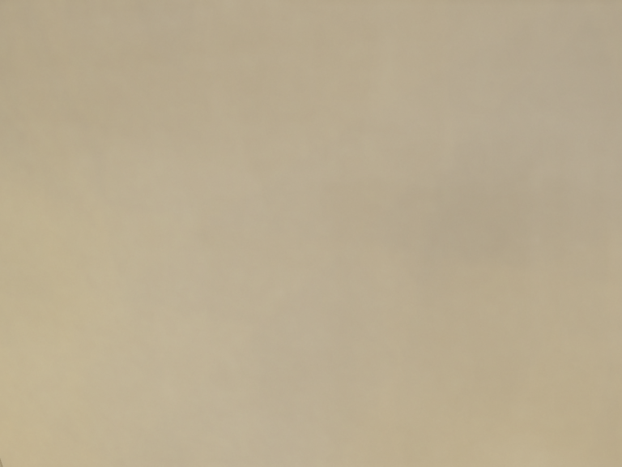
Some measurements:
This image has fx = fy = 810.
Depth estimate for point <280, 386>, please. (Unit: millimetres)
131
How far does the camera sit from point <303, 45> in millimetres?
99
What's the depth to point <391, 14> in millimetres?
94
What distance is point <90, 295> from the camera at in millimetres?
134
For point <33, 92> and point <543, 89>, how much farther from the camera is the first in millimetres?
24
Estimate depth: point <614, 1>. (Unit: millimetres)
85
